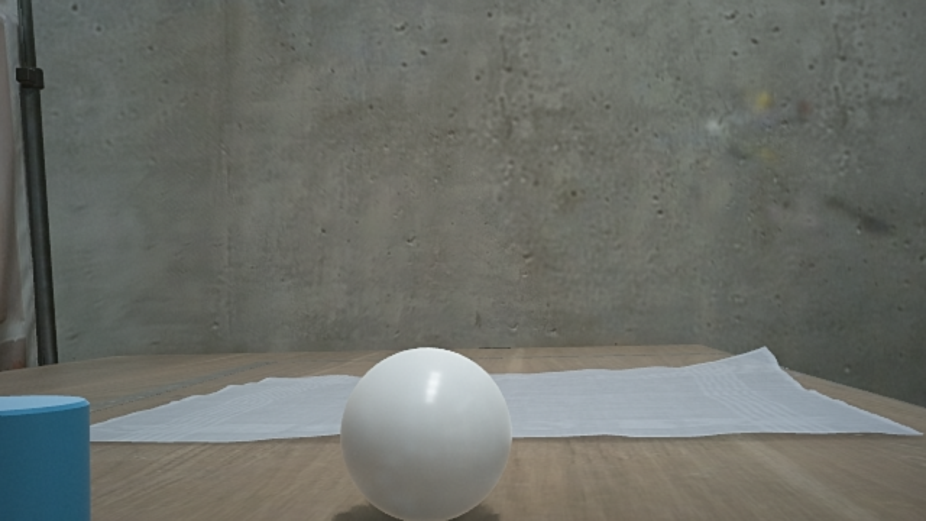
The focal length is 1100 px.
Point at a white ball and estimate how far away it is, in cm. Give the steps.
Location: (440, 427)
Endpoints: (340, 434), (511, 434)
Apparent span = 511 - 340 = 171 px
Actual span ≈ 4.5 cm
Distance from the camera = focal length * actual span / apparent span = 1100 * 4.5 / 171 = 28.9 cm
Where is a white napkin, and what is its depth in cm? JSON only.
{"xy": [602, 394], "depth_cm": 65.7}
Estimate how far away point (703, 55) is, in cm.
137.1
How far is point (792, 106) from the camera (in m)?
1.362
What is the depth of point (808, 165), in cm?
135.8
